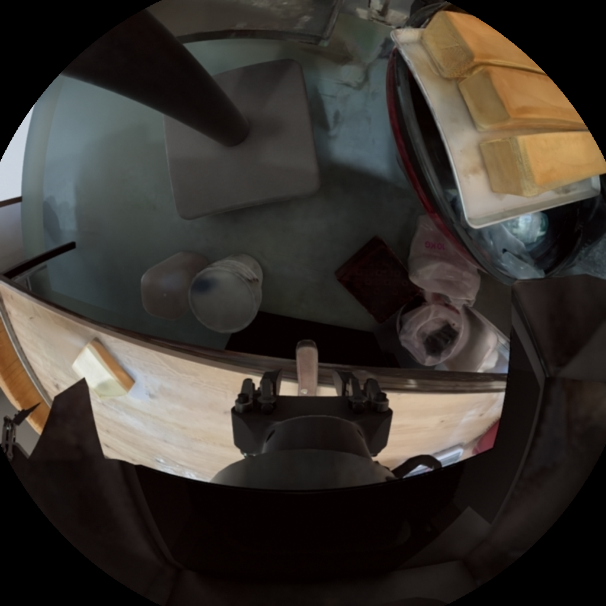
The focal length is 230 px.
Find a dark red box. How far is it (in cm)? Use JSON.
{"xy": [380, 287], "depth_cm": 109.6}
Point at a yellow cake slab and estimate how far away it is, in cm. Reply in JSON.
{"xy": [480, 112], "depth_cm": 21.8}
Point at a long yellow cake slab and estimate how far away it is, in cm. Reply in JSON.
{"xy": [526, 171], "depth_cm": 19.8}
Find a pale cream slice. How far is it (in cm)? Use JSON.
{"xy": [102, 372], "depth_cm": 23.8}
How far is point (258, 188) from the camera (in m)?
0.732
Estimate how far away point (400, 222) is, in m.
1.015
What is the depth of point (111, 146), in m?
0.776
